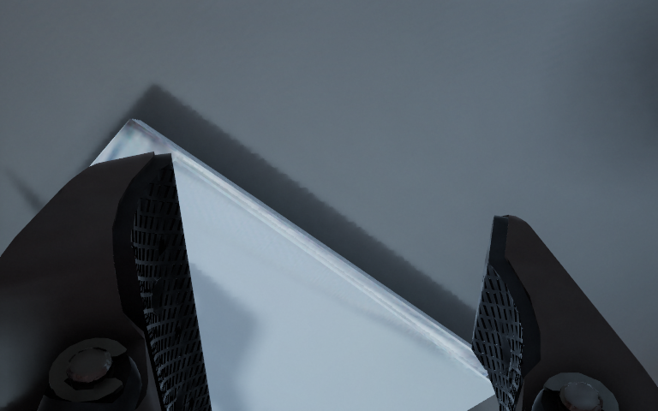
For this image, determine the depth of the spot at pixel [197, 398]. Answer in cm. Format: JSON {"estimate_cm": 13.3}
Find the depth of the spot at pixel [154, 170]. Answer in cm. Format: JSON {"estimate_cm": 10.3}
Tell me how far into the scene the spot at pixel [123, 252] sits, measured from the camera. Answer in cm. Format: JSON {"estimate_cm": 9.2}
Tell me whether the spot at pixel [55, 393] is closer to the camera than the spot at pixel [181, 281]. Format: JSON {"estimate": true}
